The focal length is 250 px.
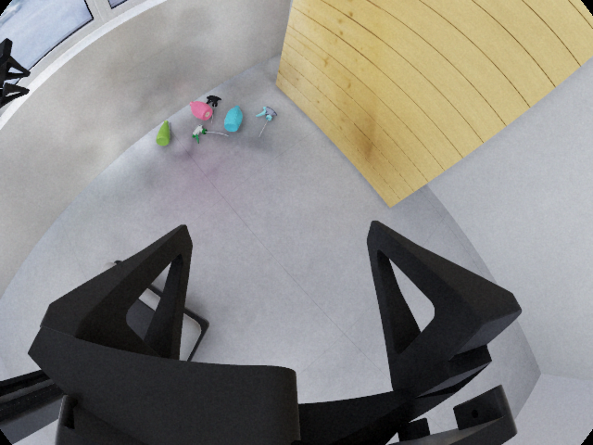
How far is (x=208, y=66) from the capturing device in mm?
1043

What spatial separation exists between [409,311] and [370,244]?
1.50 inches

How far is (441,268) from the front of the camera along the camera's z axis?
68 mm

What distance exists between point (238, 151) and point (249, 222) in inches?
13.99

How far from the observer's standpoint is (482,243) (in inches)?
43.72

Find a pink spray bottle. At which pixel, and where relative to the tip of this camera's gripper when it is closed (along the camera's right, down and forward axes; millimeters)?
[198,109], offset (-472, -558, 956)

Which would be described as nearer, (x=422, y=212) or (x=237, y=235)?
(x=237, y=235)

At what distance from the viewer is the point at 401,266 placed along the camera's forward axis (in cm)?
8.7

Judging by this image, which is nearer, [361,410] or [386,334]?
[361,410]

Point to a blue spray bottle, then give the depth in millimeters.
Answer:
[230,124], 1087 millimeters

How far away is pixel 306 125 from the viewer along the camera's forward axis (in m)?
1.21

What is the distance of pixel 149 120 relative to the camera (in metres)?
1.04

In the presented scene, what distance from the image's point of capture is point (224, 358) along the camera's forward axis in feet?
2.97

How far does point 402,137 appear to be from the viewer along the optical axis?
2.742 feet

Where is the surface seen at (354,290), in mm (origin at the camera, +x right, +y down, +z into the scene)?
(254, 299, 1044)

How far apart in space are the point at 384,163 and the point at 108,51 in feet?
3.98

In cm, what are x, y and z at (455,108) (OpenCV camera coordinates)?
(48.0, -34.6, 59.1)

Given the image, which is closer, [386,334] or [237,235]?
[386,334]

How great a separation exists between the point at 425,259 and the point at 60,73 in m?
1.11
